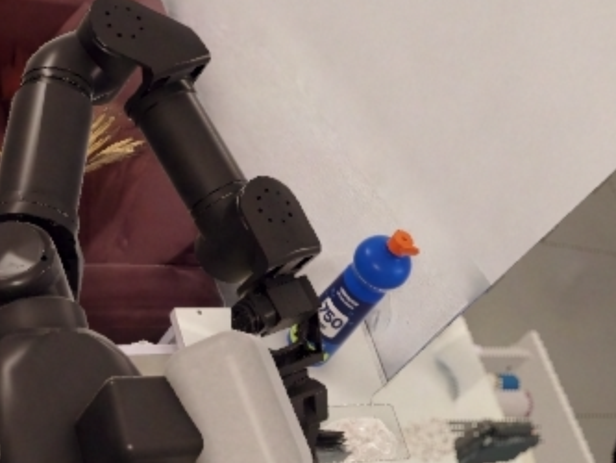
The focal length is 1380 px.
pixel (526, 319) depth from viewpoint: 5.6ft.
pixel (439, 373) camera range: 6.1ft.
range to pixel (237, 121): 7.8ft.
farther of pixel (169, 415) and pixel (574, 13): Pixel (574, 13).
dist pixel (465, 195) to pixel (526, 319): 0.7ft.
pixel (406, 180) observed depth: 6.5ft.
